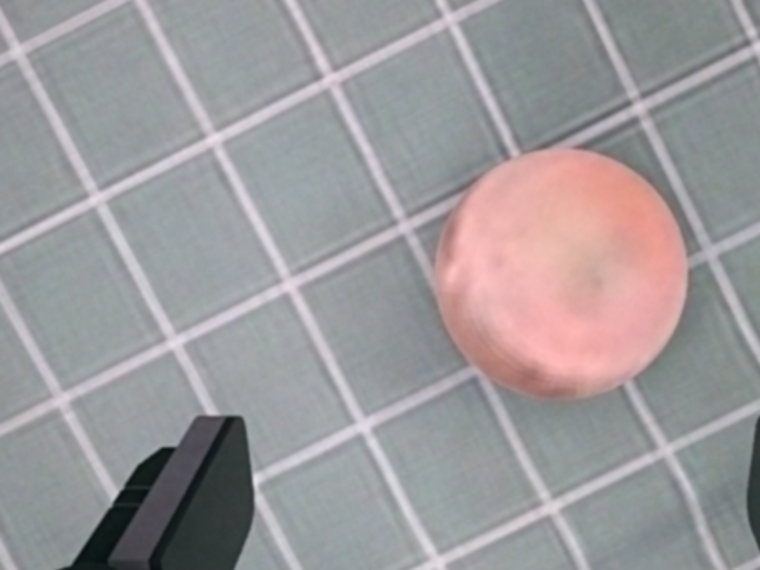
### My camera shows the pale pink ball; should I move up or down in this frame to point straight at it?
up

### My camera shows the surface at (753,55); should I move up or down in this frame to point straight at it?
up

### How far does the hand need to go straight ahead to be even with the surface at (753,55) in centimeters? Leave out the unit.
12.8

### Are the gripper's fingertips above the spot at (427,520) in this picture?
yes

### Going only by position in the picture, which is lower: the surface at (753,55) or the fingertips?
the fingertips

